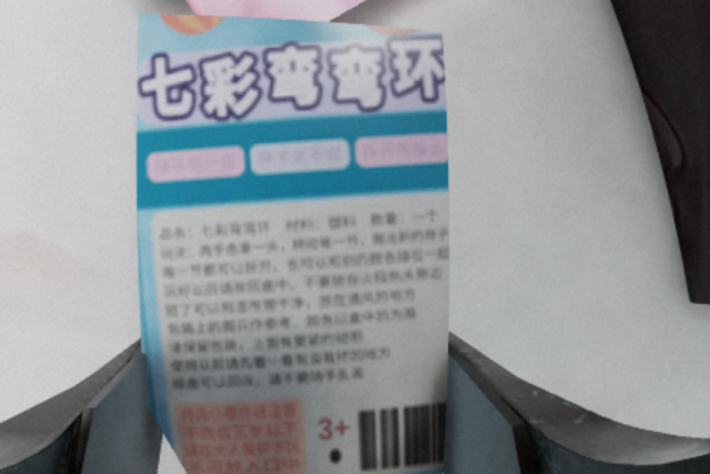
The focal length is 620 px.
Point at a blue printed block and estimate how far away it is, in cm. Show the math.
Location: (336, 238)
Endpoints: (138, 282), (449, 282)
Size in the image = 449 - 138 = 311 px
True size ~ 6.5 cm
Depth = focal length * true size / size in the image = 620 * 6.5 / 311 = 13.0 cm
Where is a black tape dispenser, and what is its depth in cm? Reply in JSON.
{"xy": [686, 60], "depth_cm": 19.0}
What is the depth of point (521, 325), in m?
0.229
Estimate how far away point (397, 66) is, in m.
0.126
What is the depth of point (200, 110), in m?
0.127
